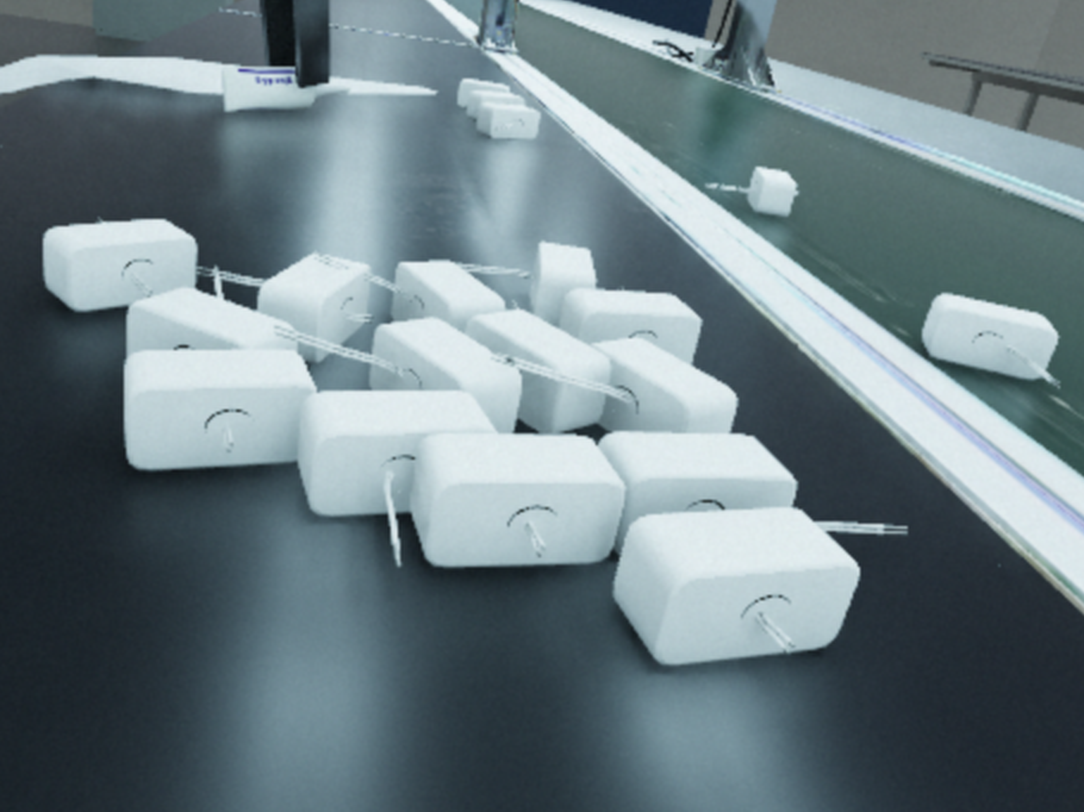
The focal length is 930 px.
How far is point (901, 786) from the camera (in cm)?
14.5
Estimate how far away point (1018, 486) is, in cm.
24.3
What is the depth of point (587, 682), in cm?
15.6
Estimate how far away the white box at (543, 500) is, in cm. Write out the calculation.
Real size ≈ 4.2 cm
Endpoints: (410, 500), (624, 500)
Size in pixels = 624 - 410 = 214 px
Depth = focal length × real size / size in pixels = 930 × 4.2 / 214 = 18.3 cm
